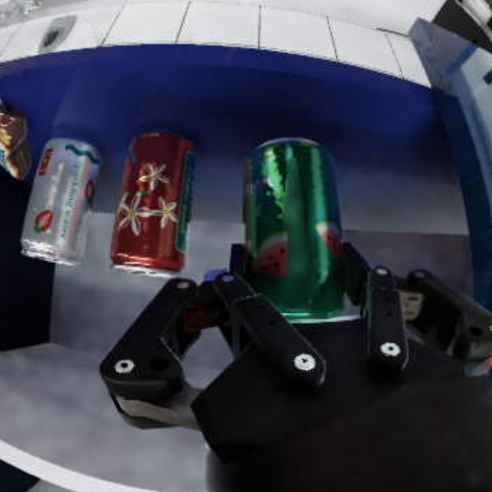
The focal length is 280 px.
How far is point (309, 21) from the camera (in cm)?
67.2
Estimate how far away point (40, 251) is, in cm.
17.1
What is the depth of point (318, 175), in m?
0.146
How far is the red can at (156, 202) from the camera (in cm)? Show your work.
True size ≈ 5.3 cm
Edge pixels: (117, 199), (191, 206)
Size in pixels = sqrt((191 - 117)^2 + (206 - 199)^2) = 74 px
Depth = focal length * true size / size in pixels = 280 * 5.3 / 74 = 20.1 cm
